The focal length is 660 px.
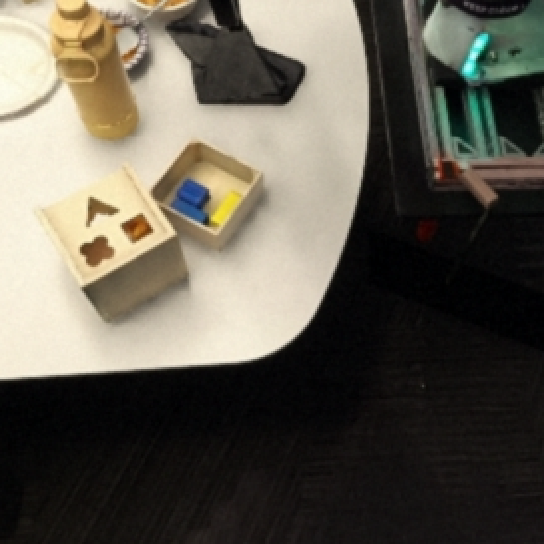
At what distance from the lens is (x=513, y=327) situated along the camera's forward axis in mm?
1772

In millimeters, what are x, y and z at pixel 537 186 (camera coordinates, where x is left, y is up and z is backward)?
(-411, 133, -983)

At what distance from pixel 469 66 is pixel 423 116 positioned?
103mm

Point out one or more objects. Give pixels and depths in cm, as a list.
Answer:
- tan water bottle (96, 108): 106.4 cm
- black cloth (254, 82): 116.1 cm
- wooden shape sorter box (96, 248): 105.3 cm

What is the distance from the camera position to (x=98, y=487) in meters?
1.648

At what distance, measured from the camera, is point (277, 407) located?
170.9cm

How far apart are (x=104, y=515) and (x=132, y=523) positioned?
2.64 inches

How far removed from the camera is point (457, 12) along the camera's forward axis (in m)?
0.949

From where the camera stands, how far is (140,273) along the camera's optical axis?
955 mm

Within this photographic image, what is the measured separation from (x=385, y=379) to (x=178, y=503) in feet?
1.912

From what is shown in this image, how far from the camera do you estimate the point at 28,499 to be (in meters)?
1.643

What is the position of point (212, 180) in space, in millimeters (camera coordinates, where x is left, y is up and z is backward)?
(95, 153, -1113)

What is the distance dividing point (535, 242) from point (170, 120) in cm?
119.9

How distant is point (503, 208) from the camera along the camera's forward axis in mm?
980

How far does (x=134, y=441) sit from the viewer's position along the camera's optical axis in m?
1.687
